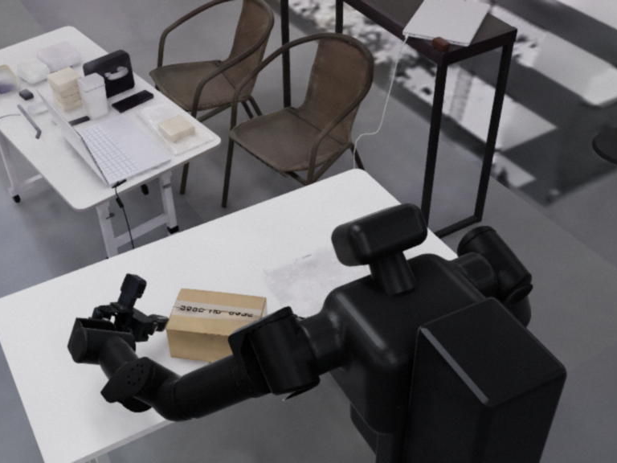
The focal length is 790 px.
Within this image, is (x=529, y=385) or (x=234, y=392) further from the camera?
(x=234, y=392)

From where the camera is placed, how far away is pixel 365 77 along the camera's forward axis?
10.650 feet

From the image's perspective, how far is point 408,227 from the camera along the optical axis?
1.366 metres

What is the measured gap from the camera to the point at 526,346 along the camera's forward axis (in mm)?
1172

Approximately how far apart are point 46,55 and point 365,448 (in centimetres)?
201.5

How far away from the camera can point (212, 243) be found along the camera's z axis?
2273 millimetres

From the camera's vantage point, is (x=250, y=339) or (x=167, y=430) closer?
(x=250, y=339)

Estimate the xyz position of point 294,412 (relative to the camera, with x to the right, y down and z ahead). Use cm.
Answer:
(-5.0, 63.9, 278.9)

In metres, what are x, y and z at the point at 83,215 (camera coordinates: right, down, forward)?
(-1.038, -0.072, 3.605)

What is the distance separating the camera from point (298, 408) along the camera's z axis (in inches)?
110.32

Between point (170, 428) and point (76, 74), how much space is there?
1.365 meters

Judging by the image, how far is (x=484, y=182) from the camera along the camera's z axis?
11.146ft

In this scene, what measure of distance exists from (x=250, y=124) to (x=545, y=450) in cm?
174.3

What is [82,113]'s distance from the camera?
2.996 m

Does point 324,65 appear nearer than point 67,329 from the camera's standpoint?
No

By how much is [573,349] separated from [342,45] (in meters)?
1.527

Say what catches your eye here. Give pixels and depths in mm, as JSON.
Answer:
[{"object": "chair", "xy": [343, 75], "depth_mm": 3359}, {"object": "laptop", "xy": [133, 157], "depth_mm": 2759}, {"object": "small beige box", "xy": [166, 127], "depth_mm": 2838}]

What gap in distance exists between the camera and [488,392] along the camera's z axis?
1.108 metres
